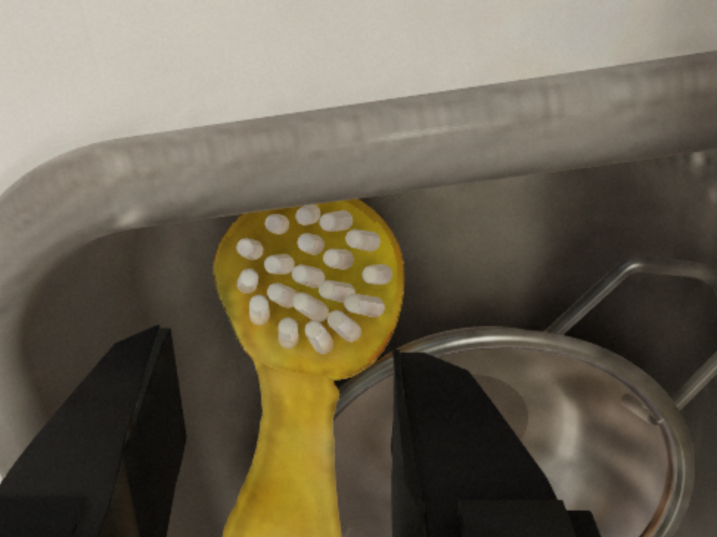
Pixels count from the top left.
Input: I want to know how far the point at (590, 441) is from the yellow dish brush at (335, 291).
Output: 9.6 cm.
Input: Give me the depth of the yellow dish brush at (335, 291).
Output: 14.3 cm.
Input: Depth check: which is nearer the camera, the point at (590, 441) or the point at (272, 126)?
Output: The point at (272, 126).
